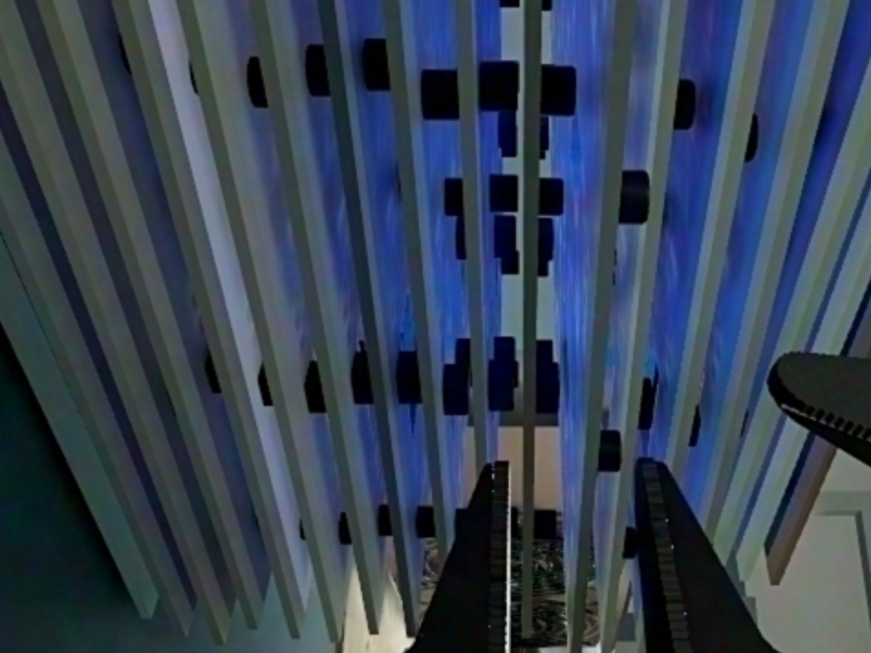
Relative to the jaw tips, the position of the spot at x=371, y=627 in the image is lower.
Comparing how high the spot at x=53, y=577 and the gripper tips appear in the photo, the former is lower.
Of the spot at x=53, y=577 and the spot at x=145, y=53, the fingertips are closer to the spot at x=145, y=53.
